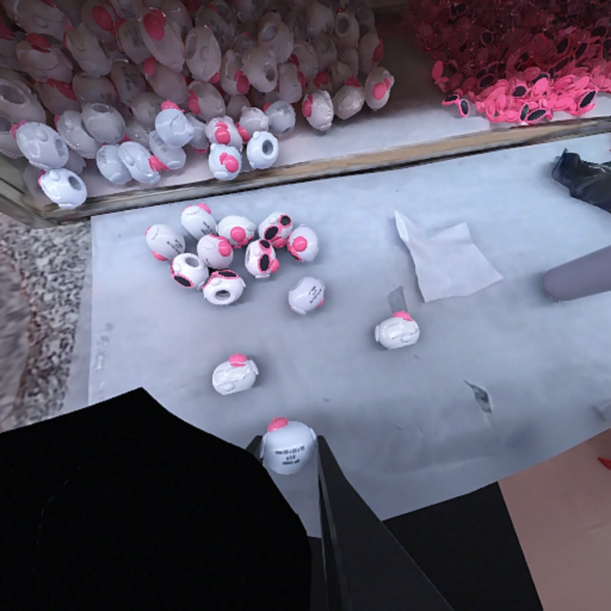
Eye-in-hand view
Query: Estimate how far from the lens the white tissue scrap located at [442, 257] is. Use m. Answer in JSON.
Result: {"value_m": 0.173}
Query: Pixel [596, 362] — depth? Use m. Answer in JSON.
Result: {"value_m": 0.155}
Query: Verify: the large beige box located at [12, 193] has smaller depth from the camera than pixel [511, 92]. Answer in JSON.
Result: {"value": true}
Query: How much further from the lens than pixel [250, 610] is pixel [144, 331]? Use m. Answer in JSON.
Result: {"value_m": 0.147}
